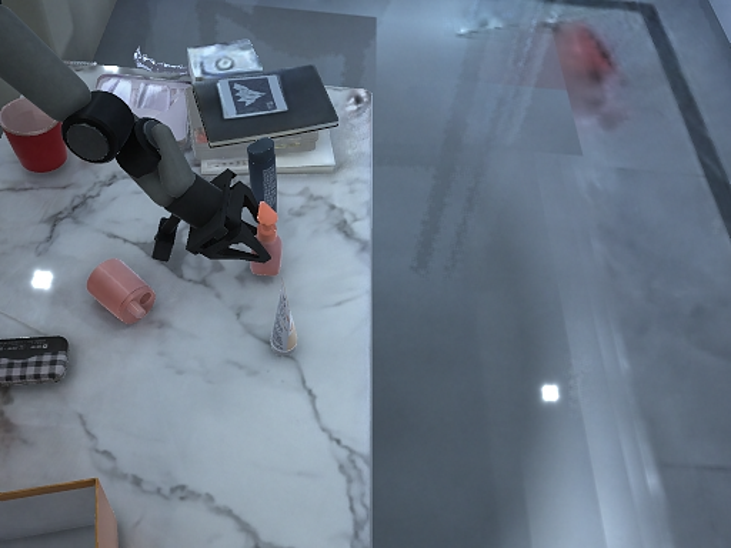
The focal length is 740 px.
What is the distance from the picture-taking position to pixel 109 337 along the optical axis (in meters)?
0.909

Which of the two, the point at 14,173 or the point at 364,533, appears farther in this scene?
the point at 14,173

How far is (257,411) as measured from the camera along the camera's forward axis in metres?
0.867

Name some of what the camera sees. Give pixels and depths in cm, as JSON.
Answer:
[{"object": "white lotion tube", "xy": [287, 328], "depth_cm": 85.5}, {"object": "black notebook", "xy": [261, 110], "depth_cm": 111.4}, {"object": "pink pump bottle", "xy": [263, 233], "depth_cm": 92.5}, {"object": "salmon pink cylinder", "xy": [140, 297], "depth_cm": 89.9}]

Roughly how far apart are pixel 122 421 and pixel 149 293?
0.533ft

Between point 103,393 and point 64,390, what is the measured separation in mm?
44

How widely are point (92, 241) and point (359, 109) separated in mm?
485

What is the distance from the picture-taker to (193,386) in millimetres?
879

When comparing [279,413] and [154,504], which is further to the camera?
[279,413]

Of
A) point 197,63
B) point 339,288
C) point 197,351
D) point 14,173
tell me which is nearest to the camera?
point 197,351

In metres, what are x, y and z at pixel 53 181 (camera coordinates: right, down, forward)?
(-0.448, -0.132, 1.058)

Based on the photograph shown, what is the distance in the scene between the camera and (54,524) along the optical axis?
0.742 meters

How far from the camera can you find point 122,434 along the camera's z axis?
32.78 inches

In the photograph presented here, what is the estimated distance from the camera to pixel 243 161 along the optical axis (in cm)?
110.1

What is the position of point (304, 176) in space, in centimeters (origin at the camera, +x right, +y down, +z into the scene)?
(-9.2, -14.8, 111.6)

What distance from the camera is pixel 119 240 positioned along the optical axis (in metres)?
1.004

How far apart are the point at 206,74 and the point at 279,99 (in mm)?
134

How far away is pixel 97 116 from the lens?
78.8cm
